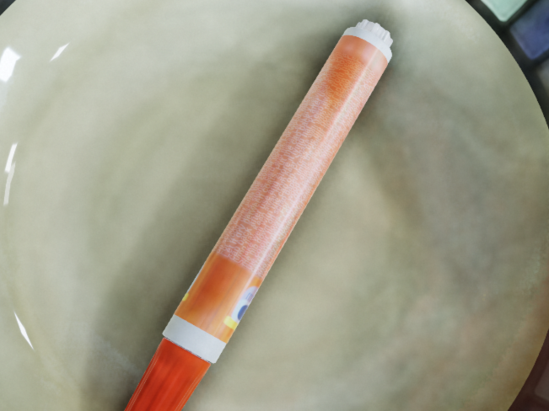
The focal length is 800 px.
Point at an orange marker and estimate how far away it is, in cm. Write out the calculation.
Position in the image: (218, 306)
Edges: (258, 173), (308, 202)
Apparent size = √((308 - 258)² + (202 - 173)²) = 58 px
True size ≈ 1.6 cm
Distance from the camera = focal length · true size / apparent size = 800 · 1.6 / 58 = 22.1 cm
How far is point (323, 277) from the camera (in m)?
0.234
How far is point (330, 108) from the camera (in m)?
0.221
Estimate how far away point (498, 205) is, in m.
0.233
